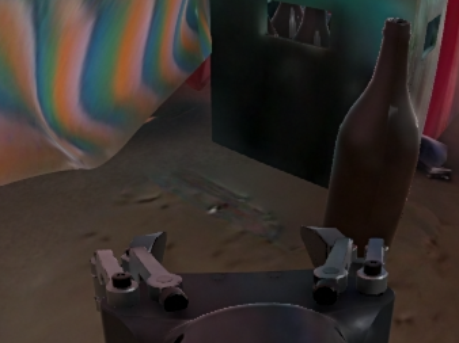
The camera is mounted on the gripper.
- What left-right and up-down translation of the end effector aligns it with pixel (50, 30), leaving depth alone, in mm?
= 138 left, 135 up
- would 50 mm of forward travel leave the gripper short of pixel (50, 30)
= Yep
